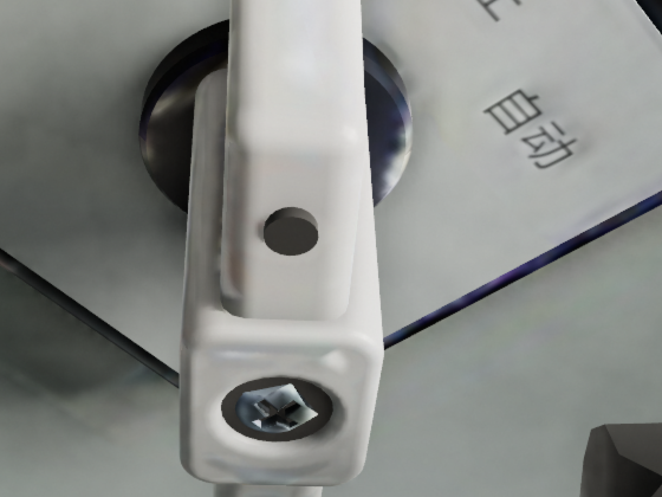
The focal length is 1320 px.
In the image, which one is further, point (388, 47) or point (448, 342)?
point (448, 342)

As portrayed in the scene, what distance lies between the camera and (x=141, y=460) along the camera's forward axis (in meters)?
0.124

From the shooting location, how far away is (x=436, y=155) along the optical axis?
0.291ft

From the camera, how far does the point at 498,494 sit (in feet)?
0.425

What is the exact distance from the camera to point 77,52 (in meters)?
0.082

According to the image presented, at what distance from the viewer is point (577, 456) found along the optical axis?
0.411 ft

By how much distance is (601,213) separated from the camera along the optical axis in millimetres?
93

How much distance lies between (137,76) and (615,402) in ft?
0.190

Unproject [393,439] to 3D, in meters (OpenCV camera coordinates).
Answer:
(0.006, 0.018, 0.123)

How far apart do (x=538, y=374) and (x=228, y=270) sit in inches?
2.28

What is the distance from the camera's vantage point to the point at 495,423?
0.397 feet

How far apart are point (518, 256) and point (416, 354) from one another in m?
0.021

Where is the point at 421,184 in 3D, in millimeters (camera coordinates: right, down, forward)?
(6, -4, 91)

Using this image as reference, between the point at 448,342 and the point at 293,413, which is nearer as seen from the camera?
the point at 293,413

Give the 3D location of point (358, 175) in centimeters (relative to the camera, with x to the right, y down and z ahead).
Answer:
(0.1, -0.3, 6.1)

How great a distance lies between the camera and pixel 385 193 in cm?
8.8

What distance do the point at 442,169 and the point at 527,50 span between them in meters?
0.011

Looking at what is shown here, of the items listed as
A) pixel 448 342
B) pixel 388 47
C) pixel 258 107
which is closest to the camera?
pixel 258 107

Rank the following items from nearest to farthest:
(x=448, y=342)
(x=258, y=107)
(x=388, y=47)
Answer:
(x=258, y=107)
(x=388, y=47)
(x=448, y=342)

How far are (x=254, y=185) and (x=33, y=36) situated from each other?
0.088 ft

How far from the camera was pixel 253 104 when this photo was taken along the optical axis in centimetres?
6.0
